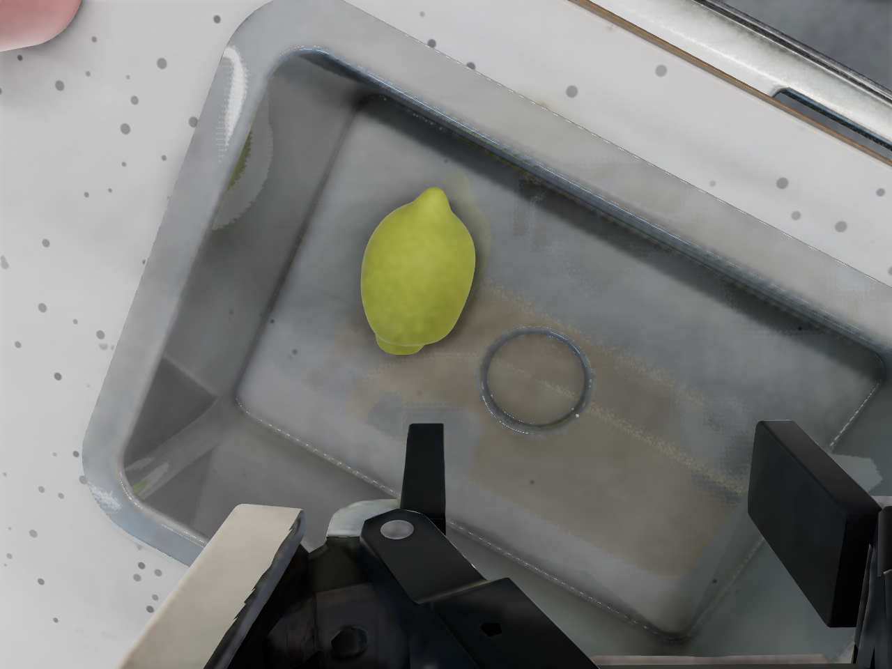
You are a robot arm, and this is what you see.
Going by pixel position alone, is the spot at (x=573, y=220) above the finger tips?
yes

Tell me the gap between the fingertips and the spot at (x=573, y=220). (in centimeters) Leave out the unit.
13.1

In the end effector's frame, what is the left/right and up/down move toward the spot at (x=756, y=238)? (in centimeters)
right by 5.0 / up by 3.1

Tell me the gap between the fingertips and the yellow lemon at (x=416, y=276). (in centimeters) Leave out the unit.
10.7

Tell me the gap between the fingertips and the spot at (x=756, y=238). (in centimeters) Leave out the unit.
8.1

